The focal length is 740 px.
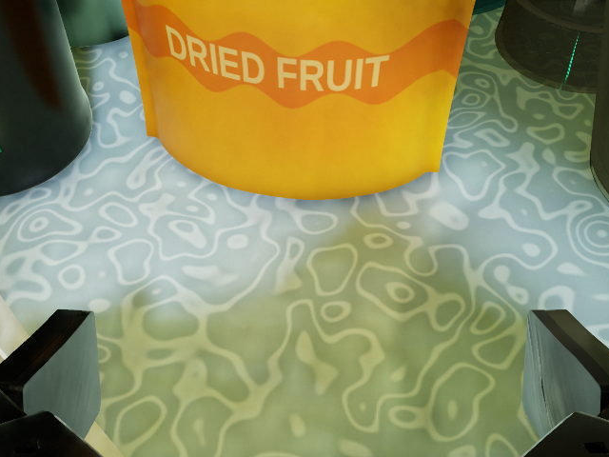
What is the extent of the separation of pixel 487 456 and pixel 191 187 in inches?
5.50

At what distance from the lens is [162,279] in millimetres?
246

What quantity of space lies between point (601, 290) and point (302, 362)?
3.89 inches

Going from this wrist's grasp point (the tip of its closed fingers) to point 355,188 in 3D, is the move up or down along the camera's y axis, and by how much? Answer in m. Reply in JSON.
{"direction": "up", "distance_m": 0.036}

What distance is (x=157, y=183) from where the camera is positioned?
0.28m

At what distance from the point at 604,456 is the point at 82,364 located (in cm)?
9.5

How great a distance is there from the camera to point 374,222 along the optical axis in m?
0.26

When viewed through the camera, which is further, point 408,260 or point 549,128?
point 549,128

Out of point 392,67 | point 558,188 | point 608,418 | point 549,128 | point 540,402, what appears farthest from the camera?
point 549,128

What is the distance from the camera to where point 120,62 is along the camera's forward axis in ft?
1.07

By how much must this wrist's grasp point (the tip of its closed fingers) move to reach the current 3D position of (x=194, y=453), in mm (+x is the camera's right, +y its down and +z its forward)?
(-32, 40, 44)

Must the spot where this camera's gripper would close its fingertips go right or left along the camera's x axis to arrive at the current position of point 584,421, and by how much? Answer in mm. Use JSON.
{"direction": "right", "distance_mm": 30}

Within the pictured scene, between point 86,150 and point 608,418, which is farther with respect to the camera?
point 86,150

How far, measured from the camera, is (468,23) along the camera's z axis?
9.03 inches

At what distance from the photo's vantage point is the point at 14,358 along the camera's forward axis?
0.12m

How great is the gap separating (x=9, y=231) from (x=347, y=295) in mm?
122

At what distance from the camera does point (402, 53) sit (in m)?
0.23

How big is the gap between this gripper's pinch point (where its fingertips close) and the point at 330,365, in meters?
0.06

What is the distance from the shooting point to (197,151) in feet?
0.88

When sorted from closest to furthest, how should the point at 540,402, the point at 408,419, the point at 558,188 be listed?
1. the point at 540,402
2. the point at 408,419
3. the point at 558,188

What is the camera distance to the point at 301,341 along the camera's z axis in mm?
228

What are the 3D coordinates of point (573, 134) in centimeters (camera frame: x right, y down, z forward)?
(10.4, -3.6, 28.5)

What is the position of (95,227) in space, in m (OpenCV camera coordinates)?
(-0.073, 0.000, 0.262)

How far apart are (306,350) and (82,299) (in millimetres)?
76

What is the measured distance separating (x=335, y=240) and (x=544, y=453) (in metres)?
0.18

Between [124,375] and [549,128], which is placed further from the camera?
[549,128]

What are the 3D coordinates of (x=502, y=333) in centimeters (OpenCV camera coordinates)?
(6.1, 3.2, 22.7)
